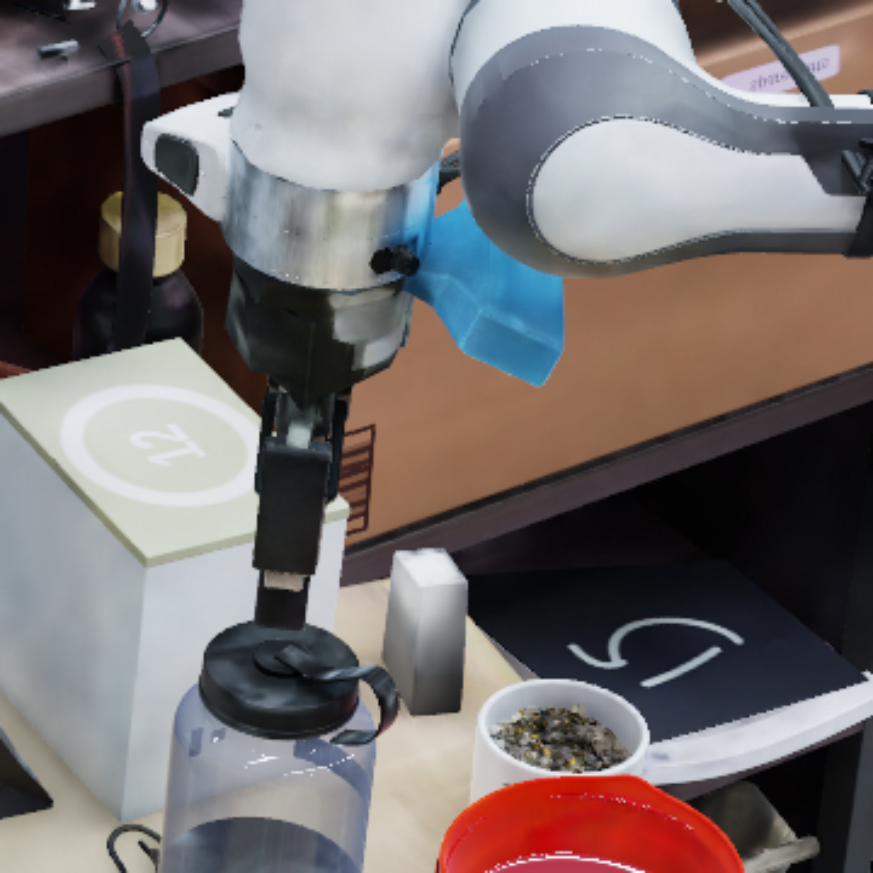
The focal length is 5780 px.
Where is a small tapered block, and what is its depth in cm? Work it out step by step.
Location: (420, 592)
Endpoints: (420, 715), (427, 548)
Apparent size = √((427 − 420)² + (715 − 548)²) = 167 px
Physical size ≈ 8.2 cm
Distance = focal length × physical size ÷ apparent size = 5780 × 8.2 ÷ 167 = 283.8 cm
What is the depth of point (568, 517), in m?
3.931
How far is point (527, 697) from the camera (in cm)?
277.2
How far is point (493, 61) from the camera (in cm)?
225.9
